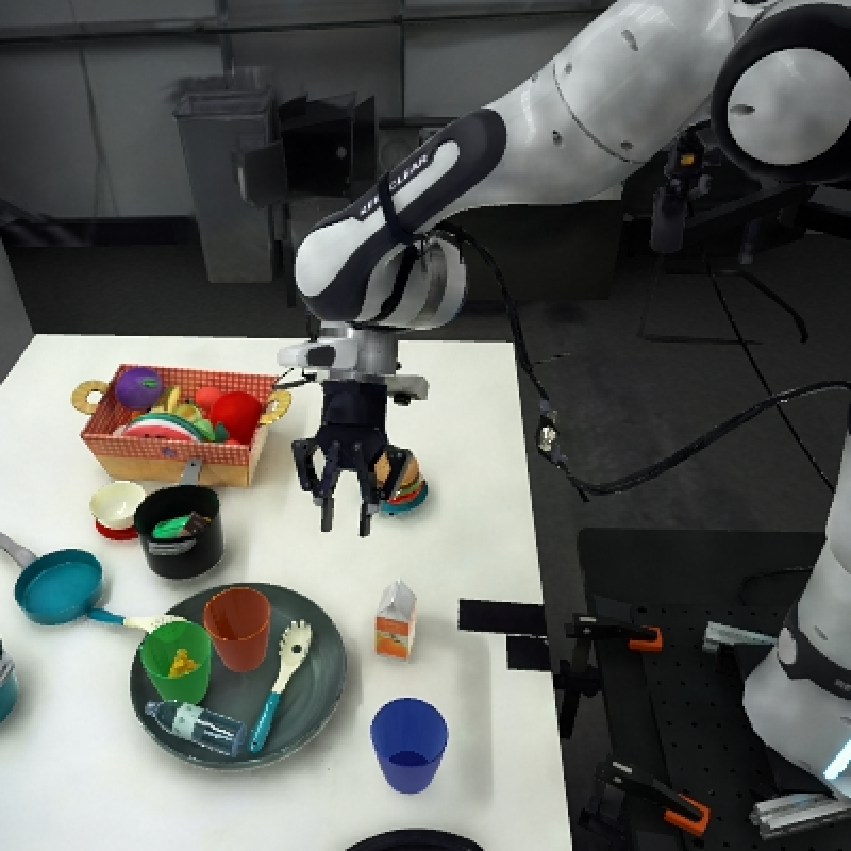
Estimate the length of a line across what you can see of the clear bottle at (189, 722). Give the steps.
Actual size: about 11.8 cm
Edge pixels: (146, 706), (244, 742)
Size in the image = sqrt((244 - 146)^2 + (742 - 706)^2) = 104 px
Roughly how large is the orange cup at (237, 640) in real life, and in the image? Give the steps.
Actual size: about 9.7 cm
Edge pixels: (237, 587), (237, 671)
Size in the image = 671 - 587 = 84 px
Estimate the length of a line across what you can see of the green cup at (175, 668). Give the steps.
Actual size: about 8.7 cm
Edge pixels: (175, 621), (175, 699)
Size in the image = 699 - 621 = 78 px
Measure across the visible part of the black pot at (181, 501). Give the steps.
Actual size: about 11.2 cm
Edge pixels: (138, 537), (221, 508)
Size in the image = sqrt((221 - 138)^2 + (537 - 508)^2) = 88 px
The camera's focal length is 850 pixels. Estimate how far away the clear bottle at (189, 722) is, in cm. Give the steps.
Distance from the camera = focal length * actual size / size in the image = 850 * 11.8 / 104 = 96.4 cm
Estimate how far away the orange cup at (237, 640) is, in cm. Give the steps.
Distance from the camera = focal length * actual size / size in the image = 850 * 9.7 / 84 = 98.2 cm
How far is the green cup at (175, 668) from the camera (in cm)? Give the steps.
Distance from the camera = focal length * actual size / size in the image = 850 * 8.7 / 78 = 94.8 cm
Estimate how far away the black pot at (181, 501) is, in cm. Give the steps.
Distance from the camera = focal length * actual size / size in the image = 850 * 11.2 / 88 = 108.2 cm
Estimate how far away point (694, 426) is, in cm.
254.0
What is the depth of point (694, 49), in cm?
58.0
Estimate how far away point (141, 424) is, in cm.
123.4
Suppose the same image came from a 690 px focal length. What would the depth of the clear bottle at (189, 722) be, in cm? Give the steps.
Distance from the camera = focal length * actual size / size in the image = 690 * 11.8 / 104 = 78.3 cm
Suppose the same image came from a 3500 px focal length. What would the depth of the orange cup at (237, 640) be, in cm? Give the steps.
Distance from the camera = focal length * actual size / size in the image = 3500 * 9.7 / 84 = 404.2 cm
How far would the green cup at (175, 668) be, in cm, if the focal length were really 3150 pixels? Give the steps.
Distance from the camera = focal length * actual size / size in the image = 3150 * 8.7 / 78 = 351.3 cm
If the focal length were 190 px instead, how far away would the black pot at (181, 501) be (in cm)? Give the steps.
Distance from the camera = focal length * actual size / size in the image = 190 * 11.2 / 88 = 24.2 cm
